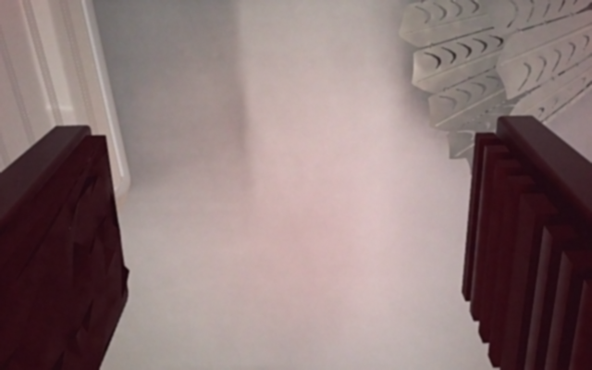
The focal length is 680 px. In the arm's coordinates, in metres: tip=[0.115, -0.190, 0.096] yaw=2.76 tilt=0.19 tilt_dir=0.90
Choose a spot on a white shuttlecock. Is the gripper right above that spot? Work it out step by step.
White shuttlecock: pixel (521, 44)
Spot straight below the gripper: above the image
Gap right in the image ≈ 0.040 m
Gap up in the image ≈ -0.006 m
Image right, in the arm's axes = (cos(yaw), sin(yaw)) = (cos(2.76), sin(2.76)) = (-0.928, 0.372)
Image up, in the arm's axes = (-sin(yaw), cos(yaw)) = (-0.372, -0.928)
Move = gap right × image right + gap up × image up = 0.040 × (-0.928, 0.372) + (-0.006) × (-0.372, -0.928) = (-0.035, 0.020) m
Goal = tip + move = (0.115, -0.190) + (-0.035, 0.020) = (0.080, -0.170) m
Distance to move = √((-0.035)² + 0.020²) = 0.040 m
Lined up (within 0.02 m)? 0.040 ≥ 0.02, so no
